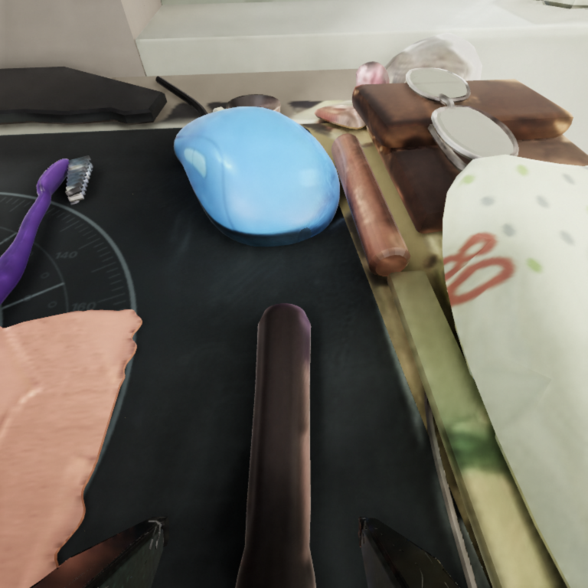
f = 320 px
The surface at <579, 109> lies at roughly 37 cm from the camera.
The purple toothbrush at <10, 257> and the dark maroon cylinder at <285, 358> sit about 13 cm from each other.
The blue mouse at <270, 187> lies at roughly 15 cm from the camera.
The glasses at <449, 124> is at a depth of 16 cm.
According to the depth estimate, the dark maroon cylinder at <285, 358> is 10 cm from the camera.
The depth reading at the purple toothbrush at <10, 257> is 14 cm.
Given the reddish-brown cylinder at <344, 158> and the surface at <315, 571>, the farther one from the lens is the reddish-brown cylinder at <344, 158>.
